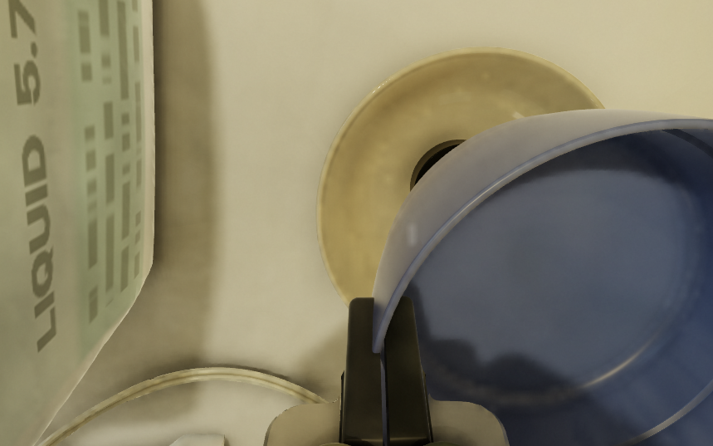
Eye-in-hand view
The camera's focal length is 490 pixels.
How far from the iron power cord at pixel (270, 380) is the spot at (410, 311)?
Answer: 207 mm
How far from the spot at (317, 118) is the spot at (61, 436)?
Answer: 216 mm
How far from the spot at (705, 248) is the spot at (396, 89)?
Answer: 128 mm
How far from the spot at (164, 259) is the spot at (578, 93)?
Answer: 220 mm
